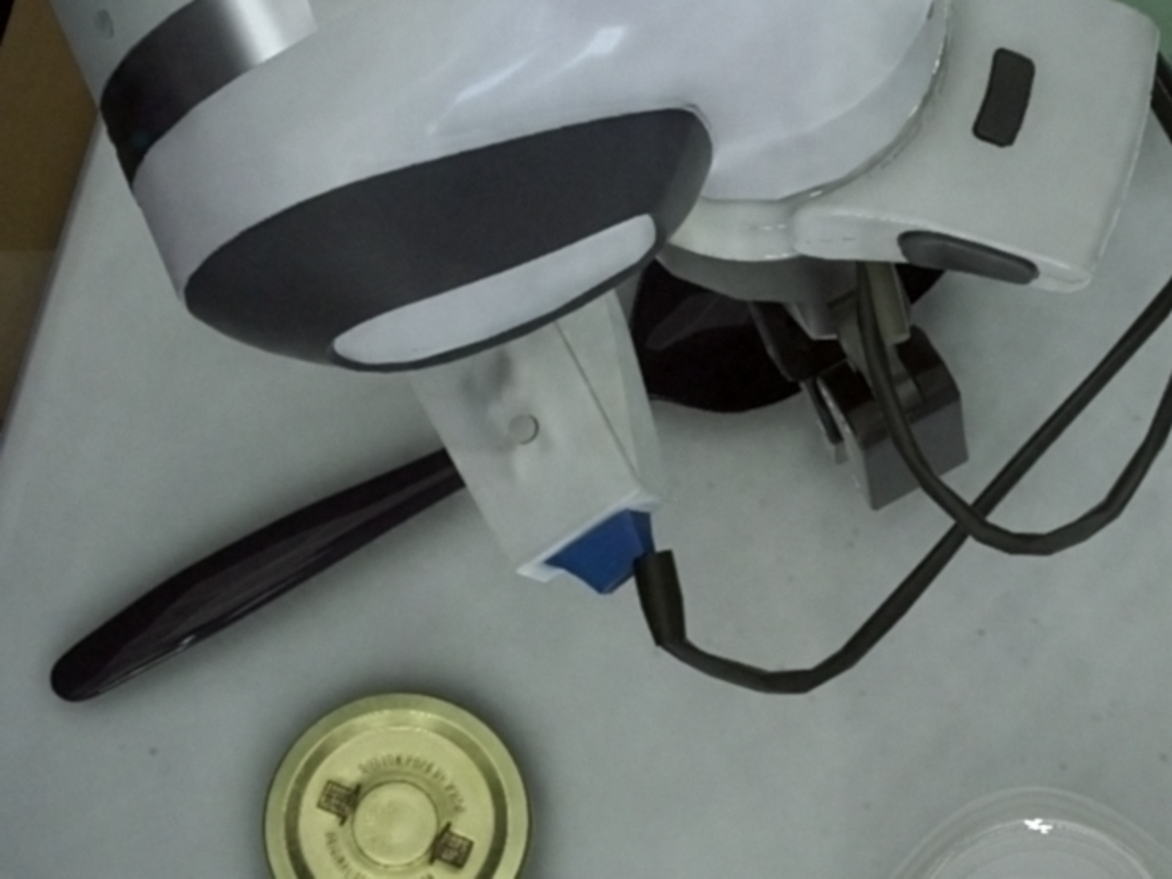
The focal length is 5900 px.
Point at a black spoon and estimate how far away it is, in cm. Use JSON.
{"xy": [255, 577], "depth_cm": 144.8}
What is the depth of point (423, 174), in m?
1.166
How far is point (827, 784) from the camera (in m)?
1.442
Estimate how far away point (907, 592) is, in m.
1.321
